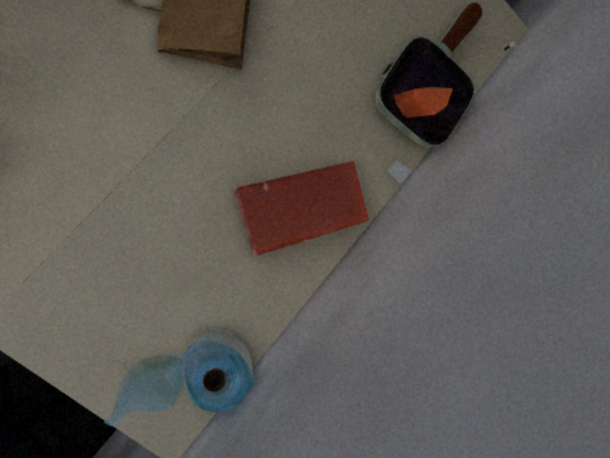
**Find the depth of the light blue plastic roll at (221, 354). In mm, please.**
710

**Compute the depth of the orange block at (414, 99) in camera coordinates. In mm, please.**
828

**whether pixel (570, 410) is farther from the viewer than the green pan at (426, 68)**
No.

